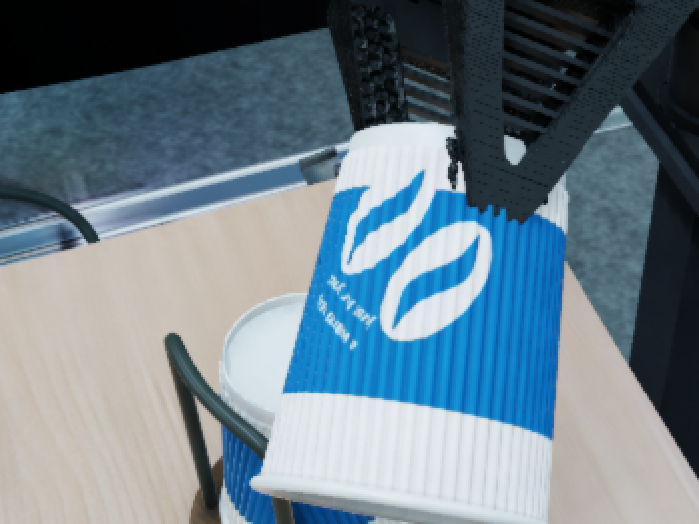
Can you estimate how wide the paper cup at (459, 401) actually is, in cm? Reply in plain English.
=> The paper cup at (459, 401) measures 6.3 centimeters across.
